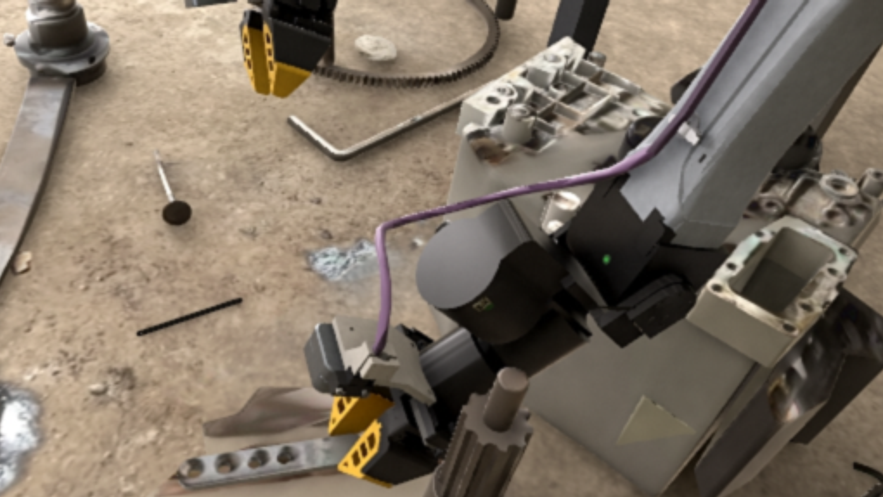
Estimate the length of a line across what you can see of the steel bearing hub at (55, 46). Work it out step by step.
Actual size ≈ 11.1 cm
Endpoints: (29, 73), (85, 17)
Size in pixels = √((85 − 29)² + (73 − 17)²) = 79 px
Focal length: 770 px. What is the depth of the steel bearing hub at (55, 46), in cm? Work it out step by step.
Depth = focal length × actual size / size in pixels = 770 × 11.1 / 79 = 108.2 cm
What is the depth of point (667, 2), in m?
1.454
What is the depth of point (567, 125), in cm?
74.2
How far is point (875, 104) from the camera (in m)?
1.273
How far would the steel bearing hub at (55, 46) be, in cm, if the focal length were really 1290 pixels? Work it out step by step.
Depth = focal length × actual size / size in pixels = 1290 × 11.1 / 79 = 181.3 cm
